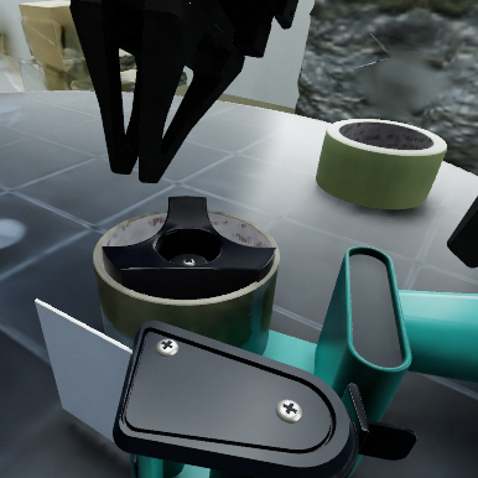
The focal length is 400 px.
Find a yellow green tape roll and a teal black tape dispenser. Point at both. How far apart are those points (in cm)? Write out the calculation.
Yellow green tape roll: pixel (390, 181), depth ≈ 32.1 cm
Teal black tape dispenser: pixel (195, 435), depth ≈ 9.4 cm
Gap across the image ≈ 19.2 cm
Depth gap = 32.1 - 9.4 = 22.7 cm
Total distance = sqrt(gap across the image^2 + depth gap^2) = sqrt(19.2^2 + 22.7^2) = 29.7 cm
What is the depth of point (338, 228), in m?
0.310
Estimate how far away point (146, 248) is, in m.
0.179
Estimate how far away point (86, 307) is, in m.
0.228
